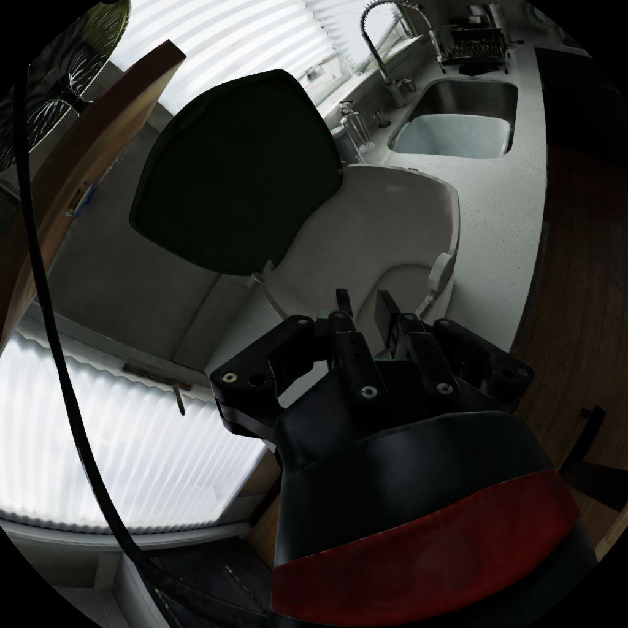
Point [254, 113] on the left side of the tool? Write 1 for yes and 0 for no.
1
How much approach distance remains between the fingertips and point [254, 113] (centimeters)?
roughly 18.2 cm
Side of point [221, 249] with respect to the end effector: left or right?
left
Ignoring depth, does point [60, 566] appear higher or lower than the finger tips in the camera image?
lower
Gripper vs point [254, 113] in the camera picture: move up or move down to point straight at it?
up
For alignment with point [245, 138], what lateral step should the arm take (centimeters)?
11.9 cm left
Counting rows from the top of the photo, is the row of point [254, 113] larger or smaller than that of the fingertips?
smaller
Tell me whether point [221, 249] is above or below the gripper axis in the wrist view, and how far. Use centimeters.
0.7 cm up
